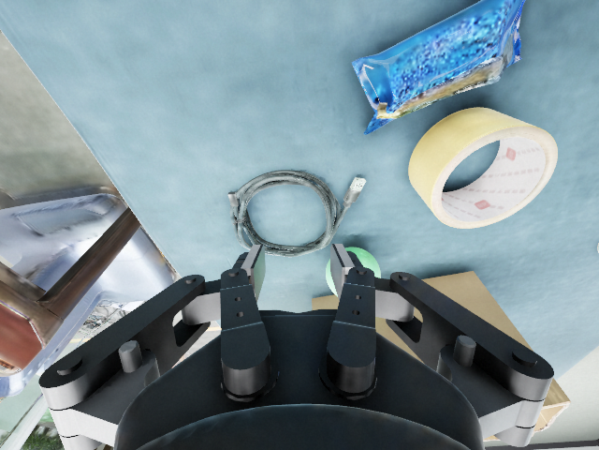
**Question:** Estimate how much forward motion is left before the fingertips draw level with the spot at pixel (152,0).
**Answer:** 0.055m from the fingertips.

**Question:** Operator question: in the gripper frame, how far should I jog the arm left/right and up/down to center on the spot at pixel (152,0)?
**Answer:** Move the gripper 0.097m to the left and 0.164m up.

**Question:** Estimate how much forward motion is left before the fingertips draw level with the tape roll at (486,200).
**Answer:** 0.080m from the fingertips.

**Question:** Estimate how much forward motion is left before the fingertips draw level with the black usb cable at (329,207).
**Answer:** 0.104m from the fingertips.

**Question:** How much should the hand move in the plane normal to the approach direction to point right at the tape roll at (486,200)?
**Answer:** Go 0.178m to the right and 0.024m up.

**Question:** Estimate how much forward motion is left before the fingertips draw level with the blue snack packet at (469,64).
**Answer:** 0.032m from the fingertips.

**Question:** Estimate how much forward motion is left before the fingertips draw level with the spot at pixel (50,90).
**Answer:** 0.074m from the fingertips.

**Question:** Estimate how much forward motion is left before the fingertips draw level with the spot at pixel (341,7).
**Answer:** 0.057m from the fingertips.

